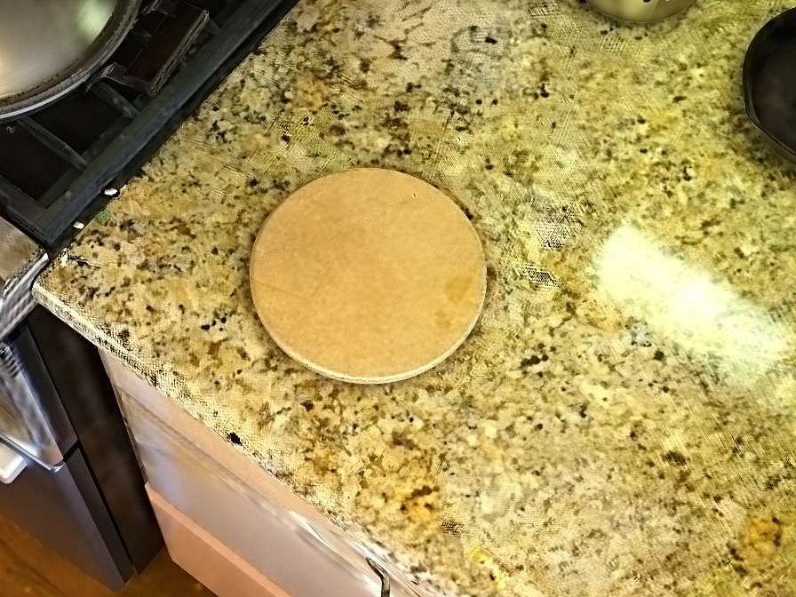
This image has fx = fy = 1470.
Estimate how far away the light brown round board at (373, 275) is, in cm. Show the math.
Real size ≈ 18.0 cm
Edge pixels: (249, 275), (486, 275)
Size in pixels = 486 - 249 = 237 px
Depth = focal length * real size / size in pixels = 1470 * 18.0 / 237 = 111.6 cm
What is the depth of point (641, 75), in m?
1.202
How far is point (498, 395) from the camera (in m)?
1.089
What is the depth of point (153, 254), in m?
1.129
